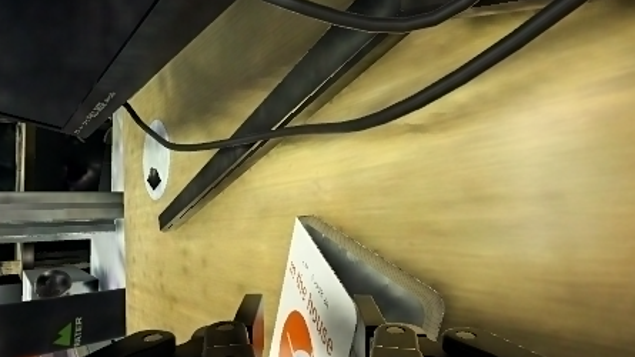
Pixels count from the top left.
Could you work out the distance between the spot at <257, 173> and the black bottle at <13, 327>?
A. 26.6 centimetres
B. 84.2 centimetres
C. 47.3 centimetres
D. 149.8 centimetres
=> C
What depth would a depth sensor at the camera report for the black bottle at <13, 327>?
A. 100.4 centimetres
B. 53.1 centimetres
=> B
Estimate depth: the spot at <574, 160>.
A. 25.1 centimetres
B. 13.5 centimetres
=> B
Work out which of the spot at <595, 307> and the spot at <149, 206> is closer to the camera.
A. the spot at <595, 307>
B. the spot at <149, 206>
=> A
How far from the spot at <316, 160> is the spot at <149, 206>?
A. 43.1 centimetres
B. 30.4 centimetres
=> B
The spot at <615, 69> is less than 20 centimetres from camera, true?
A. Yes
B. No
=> A
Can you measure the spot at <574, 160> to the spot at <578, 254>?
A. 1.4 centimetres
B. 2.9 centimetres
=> B
